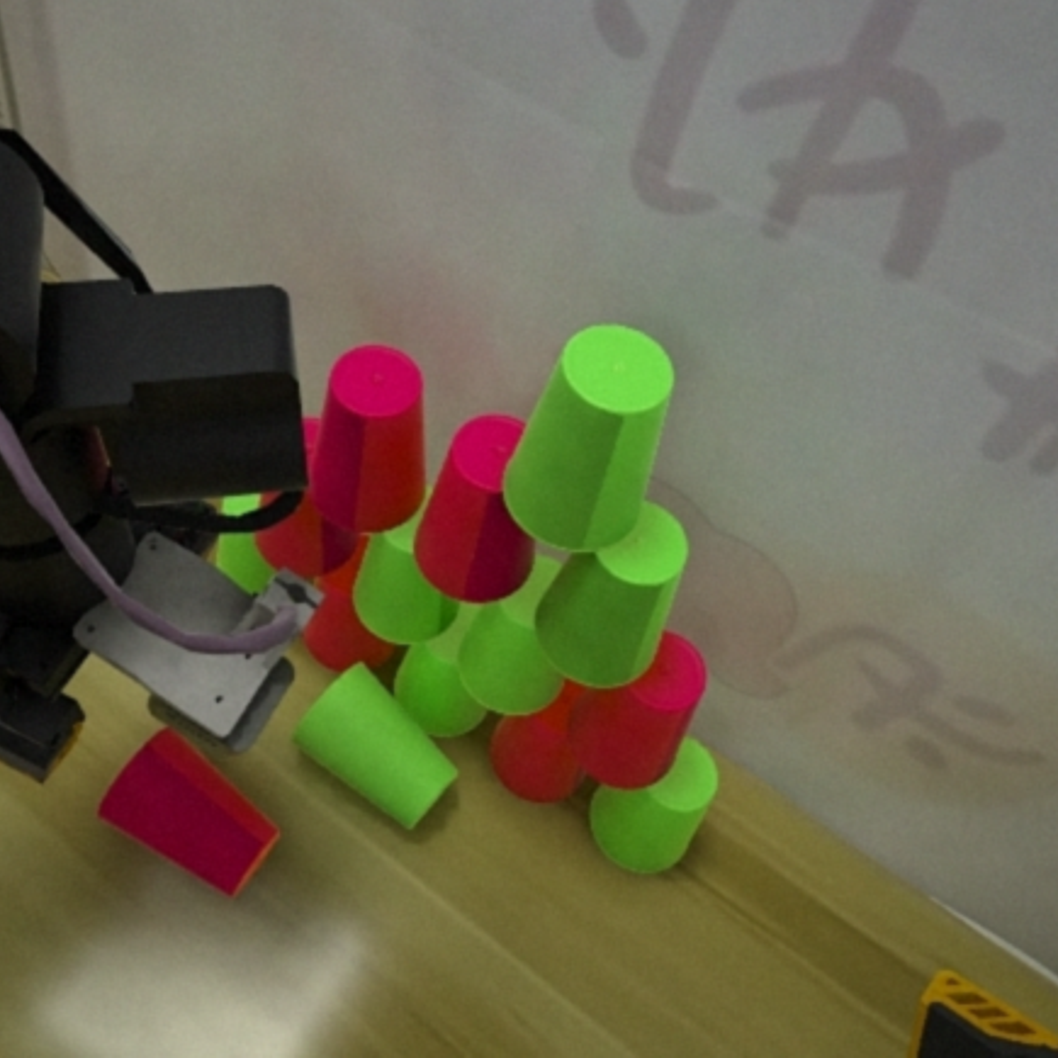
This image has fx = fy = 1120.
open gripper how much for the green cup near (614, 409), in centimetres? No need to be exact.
5
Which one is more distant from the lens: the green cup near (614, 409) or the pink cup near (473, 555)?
pink cup
